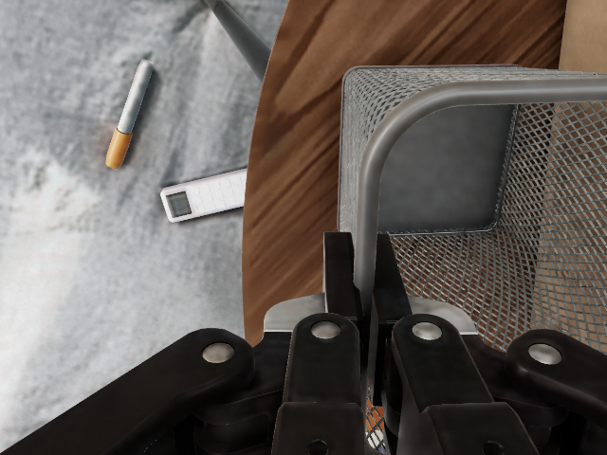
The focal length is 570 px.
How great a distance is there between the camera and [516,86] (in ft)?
0.33

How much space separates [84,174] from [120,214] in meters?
0.07

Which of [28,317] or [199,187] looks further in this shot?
[28,317]

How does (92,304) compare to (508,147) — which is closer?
(508,147)

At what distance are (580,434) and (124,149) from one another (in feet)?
2.23

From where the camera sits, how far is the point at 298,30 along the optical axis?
21.6 centimetres

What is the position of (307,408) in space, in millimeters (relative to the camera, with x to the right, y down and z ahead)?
(1, 24, 77)

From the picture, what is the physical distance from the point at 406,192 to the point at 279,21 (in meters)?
0.50

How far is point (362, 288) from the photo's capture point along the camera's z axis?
0.12 metres

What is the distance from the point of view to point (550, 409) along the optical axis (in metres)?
0.09

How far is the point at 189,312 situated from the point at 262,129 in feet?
2.08

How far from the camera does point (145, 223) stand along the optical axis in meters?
0.77

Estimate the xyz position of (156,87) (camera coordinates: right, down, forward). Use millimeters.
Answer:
(-178, -169, 690)

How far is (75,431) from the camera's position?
0.08 metres

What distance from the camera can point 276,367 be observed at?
99 mm

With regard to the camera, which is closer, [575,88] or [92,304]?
[575,88]

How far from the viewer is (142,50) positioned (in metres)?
0.67

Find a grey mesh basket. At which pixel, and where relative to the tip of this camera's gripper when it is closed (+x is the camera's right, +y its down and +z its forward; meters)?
(402,129), offset (0.005, -0.028, -0.043)
